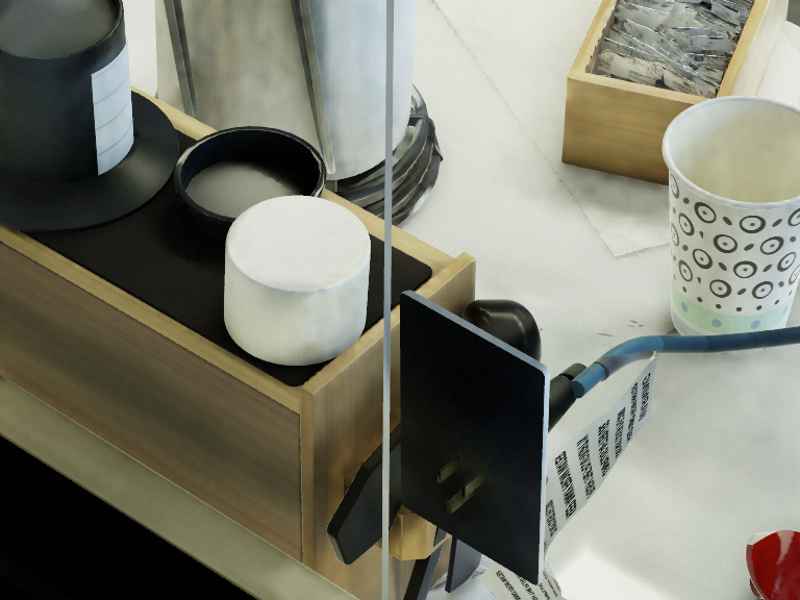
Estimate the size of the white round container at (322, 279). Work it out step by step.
True span: about 7.5 cm
Edge pixels: (295, 365), (299, 195)
Span in the image = sqrt((299 - 295)^2 + (365 - 195)^2) = 170 px
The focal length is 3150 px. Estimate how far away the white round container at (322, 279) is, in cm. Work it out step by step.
Depth = focal length * true span / span in the image = 3150 * 7.5 / 170 = 139.0 cm
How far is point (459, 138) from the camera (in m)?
1.774
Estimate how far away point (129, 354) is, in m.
1.405
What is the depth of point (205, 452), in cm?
140.8
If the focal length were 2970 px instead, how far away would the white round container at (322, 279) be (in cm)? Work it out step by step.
Depth = focal length * true span / span in the image = 2970 * 7.5 / 170 = 131.0 cm
